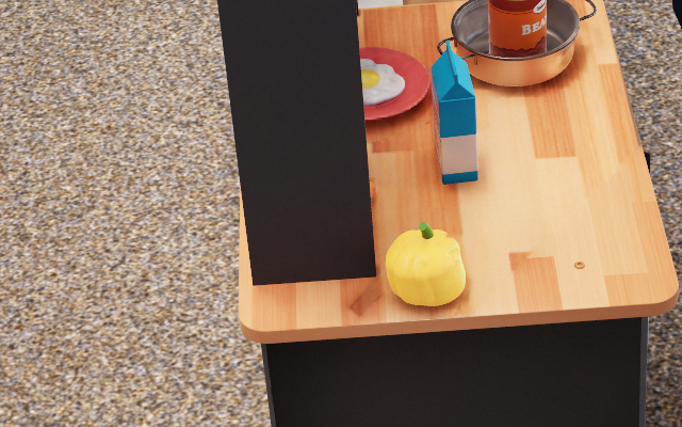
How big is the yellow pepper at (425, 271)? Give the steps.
Real size ~ 5.1 cm
Endpoints: (415, 230), (434, 306)
Size in pixels = sqrt((434 - 415)**2 + (306 - 230)**2) = 78 px
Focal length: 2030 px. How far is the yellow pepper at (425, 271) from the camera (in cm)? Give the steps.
Depth = focal length * real size / size in pixels = 2030 * 5.1 / 78 = 132.7 cm
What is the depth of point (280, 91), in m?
1.274
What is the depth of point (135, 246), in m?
2.265
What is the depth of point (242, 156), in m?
1.305
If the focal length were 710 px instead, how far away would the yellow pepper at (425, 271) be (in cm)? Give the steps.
Depth = focal length * real size / size in pixels = 710 * 5.1 / 78 = 46.4 cm
